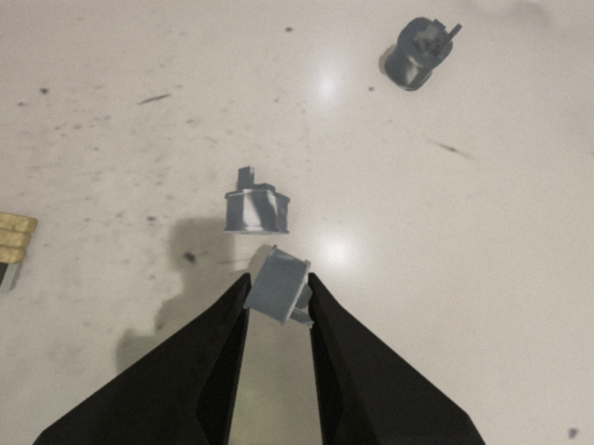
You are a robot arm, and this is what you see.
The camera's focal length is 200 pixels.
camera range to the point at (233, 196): 4 in.
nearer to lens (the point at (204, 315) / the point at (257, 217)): The point at (204, 315).
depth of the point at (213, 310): 3 in.
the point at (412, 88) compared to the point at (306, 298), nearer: The point at (306, 298).
